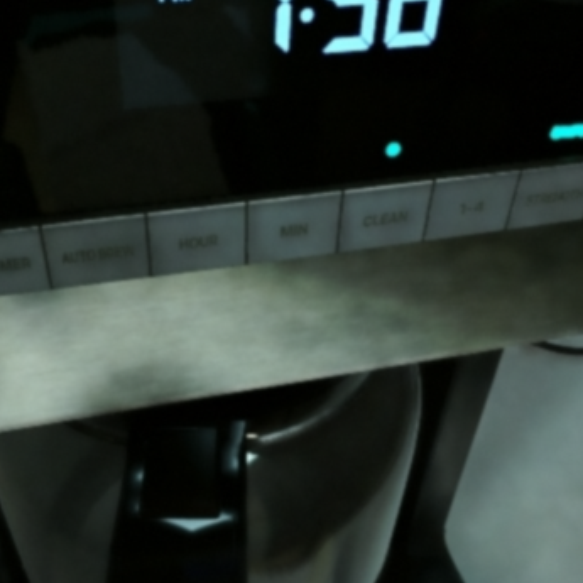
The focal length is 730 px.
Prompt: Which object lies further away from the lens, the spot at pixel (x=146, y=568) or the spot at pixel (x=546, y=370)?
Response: the spot at pixel (x=546, y=370)

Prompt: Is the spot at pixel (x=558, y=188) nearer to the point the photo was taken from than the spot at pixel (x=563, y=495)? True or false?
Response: true

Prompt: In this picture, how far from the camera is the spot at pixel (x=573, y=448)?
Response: 60.8 cm

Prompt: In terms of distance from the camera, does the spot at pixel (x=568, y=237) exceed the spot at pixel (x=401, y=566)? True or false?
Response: false

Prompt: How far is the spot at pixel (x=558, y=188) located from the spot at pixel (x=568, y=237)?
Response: 1.4 cm

